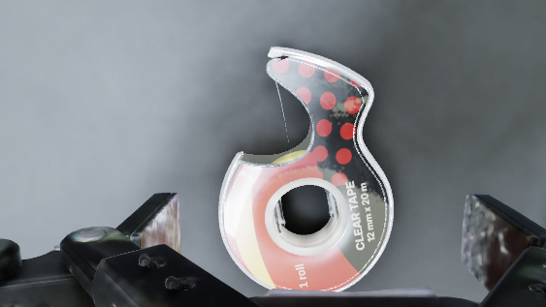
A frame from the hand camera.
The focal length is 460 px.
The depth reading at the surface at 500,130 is 7in.
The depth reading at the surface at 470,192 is 7in.
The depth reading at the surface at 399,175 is 7in.
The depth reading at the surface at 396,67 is 7in.
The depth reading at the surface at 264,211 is 7in.
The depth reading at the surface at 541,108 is 7in.
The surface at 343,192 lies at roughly 7in from the camera.
